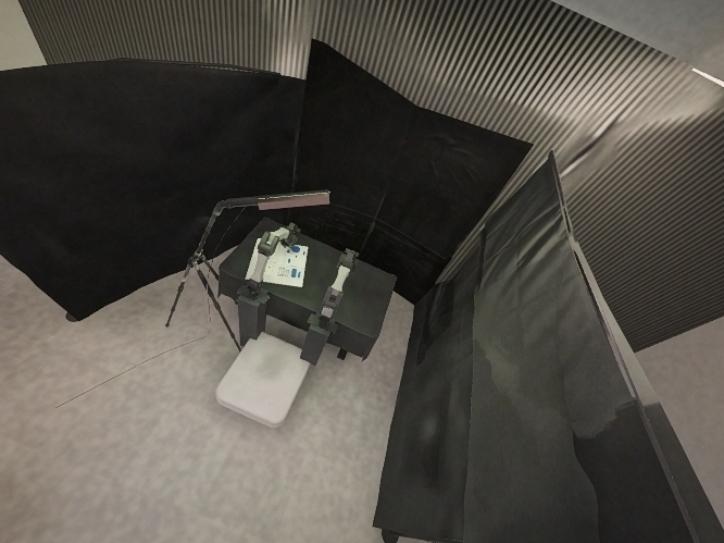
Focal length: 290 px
the light stand @ <275, 202> camera range	1.5 m
depth of pixel <38, 326>	2.2 m
pixel <59, 418> depth	2.0 m
camera proximity pixel <423, 381> vs pixel <526, 84>	pixel <526, 84>
depth difference (pixel <432, 313> farther than pixel <284, 19>)	0.9 m
Euclidean the light stand @ <275, 202>–pixel <44, 458>	2.0 m
